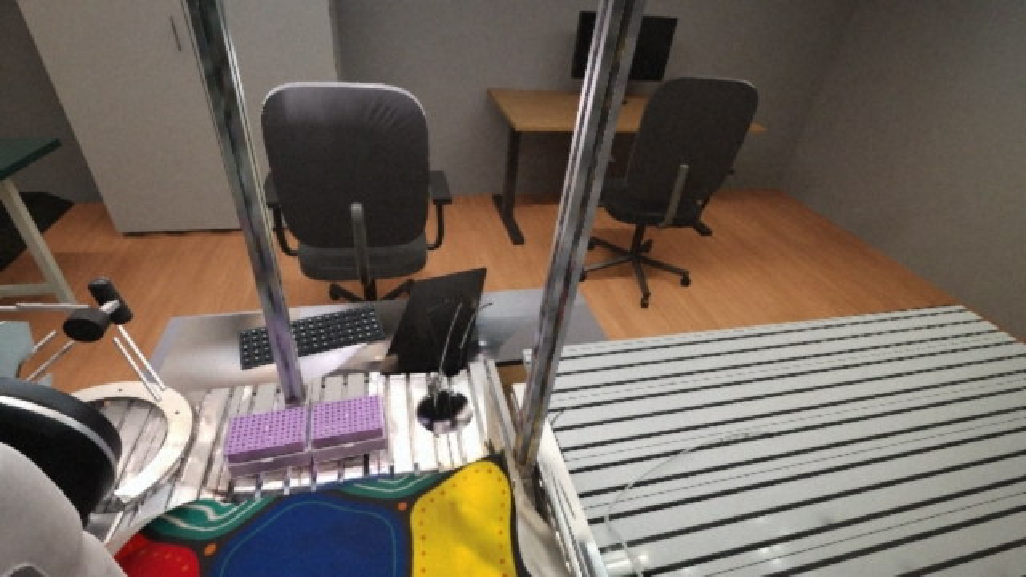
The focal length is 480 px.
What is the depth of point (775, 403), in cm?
89.5
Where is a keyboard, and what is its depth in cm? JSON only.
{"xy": [366, 327], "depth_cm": 107.0}
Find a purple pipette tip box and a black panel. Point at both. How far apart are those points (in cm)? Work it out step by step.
Purple pipette tip box: pixel (342, 417), depth ~ 79.8 cm
Black panel: pixel (440, 321), depth ~ 106.1 cm
Offset in the image plane ~ 18.7 cm
Depth offset = 106.1 - 79.8 = 26.3 cm
Distance = sqrt(offset in the image plane**2 + depth offset**2) = sqrt(18.7**2 + 26.3**2) = 32.3 cm
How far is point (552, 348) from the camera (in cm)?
62.2
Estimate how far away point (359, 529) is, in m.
0.71
